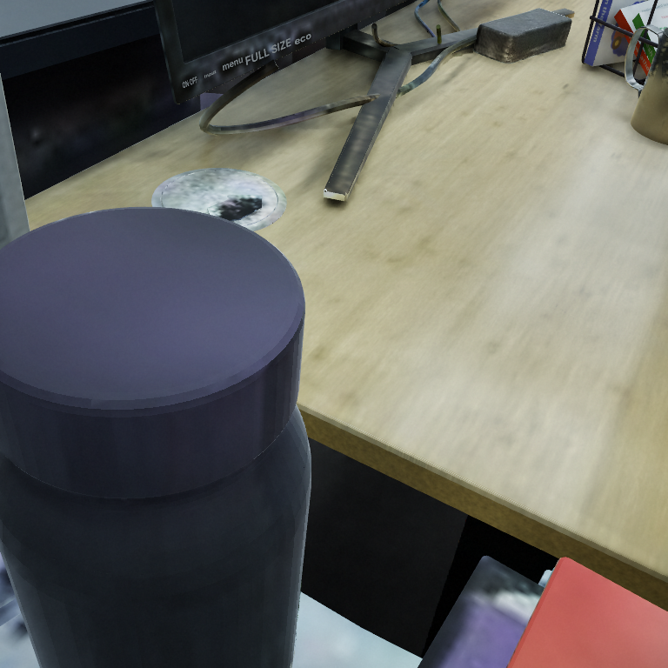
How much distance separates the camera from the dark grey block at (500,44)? Somewhere near 80.1 cm.
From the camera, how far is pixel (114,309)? Close to 14.6 cm.
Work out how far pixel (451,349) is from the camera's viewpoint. Its depth is about 42.3 cm.
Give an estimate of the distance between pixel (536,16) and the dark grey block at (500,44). It comes to 9.2 cm.
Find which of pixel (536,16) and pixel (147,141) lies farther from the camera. pixel (536,16)
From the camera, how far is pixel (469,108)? It's about 70.2 cm away.
